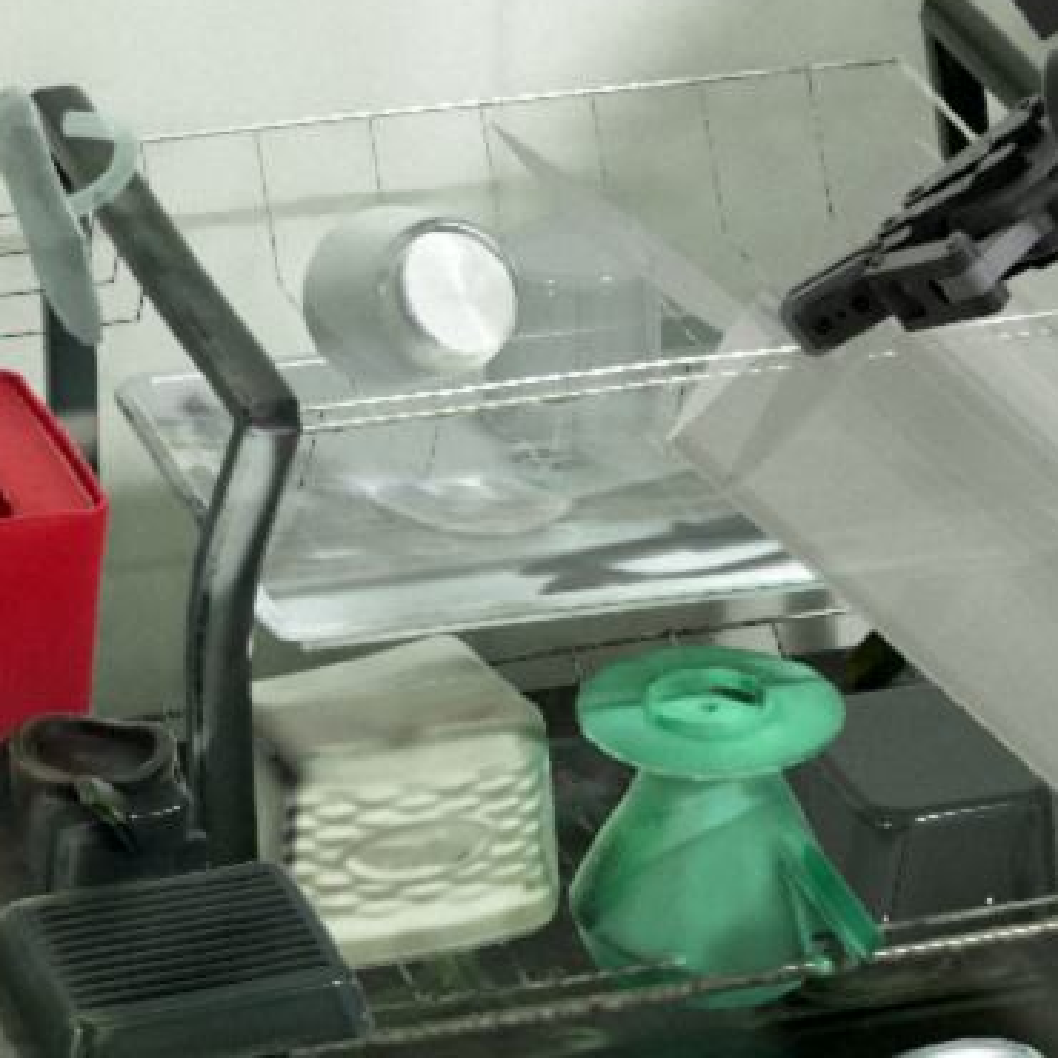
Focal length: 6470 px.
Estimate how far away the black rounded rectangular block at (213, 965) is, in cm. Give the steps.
True size ≈ 10.4 cm
Endpoints: (12, 999), (337, 945)
Apparent size = √((337 - 12)² + (999 - 945)²) = 329 px
Depth = focal length × true size / apparent size = 6470 × 10.4 / 329 = 204.5 cm
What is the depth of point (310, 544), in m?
2.56
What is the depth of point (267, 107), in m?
2.73
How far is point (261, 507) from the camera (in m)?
2.42
